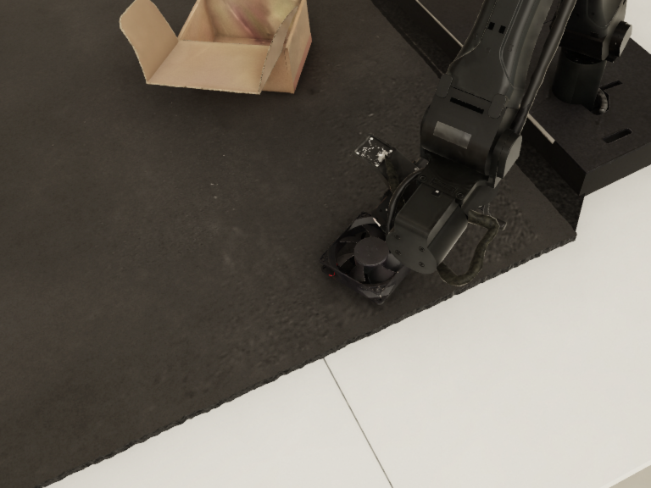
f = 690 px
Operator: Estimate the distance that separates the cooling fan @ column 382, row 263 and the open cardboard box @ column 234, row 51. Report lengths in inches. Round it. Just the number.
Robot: 16
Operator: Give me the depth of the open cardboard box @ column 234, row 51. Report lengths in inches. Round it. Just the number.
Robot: 39
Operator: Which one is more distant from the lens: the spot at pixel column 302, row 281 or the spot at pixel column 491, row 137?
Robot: spot at pixel column 302, row 281
